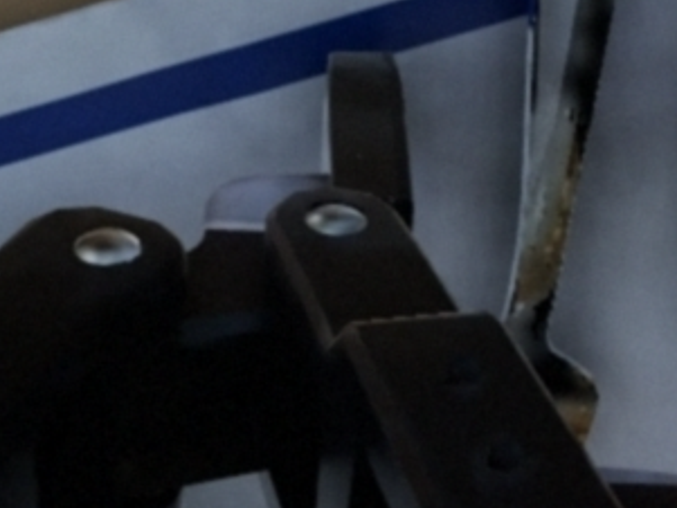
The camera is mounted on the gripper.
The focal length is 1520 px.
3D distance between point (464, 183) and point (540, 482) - 9.8 cm
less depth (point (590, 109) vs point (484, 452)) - point (484, 452)
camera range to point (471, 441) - 9.3 cm
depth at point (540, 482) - 9.0 cm
